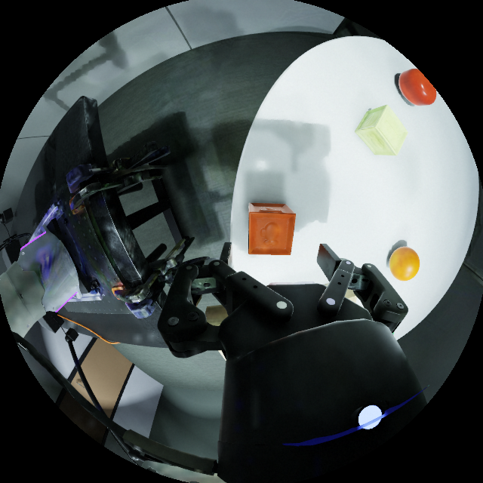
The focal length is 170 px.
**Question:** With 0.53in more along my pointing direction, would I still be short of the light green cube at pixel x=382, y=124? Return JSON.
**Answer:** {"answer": true}

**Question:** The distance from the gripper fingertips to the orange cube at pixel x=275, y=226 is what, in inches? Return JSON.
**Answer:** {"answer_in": 1.2}

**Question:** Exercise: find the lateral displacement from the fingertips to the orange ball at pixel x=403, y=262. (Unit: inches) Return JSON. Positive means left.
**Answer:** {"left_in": -10.4}

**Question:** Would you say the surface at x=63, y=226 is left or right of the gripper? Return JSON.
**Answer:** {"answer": "left"}

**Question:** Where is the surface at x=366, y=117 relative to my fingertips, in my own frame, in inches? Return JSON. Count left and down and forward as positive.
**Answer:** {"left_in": -6.1, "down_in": -7.2, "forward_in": 2.8}

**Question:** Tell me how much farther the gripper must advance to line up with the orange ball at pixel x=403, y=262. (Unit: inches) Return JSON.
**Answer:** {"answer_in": 1.2}

